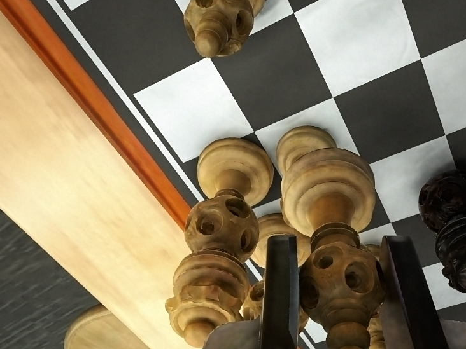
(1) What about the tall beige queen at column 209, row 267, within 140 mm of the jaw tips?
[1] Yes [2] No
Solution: [1] Yes
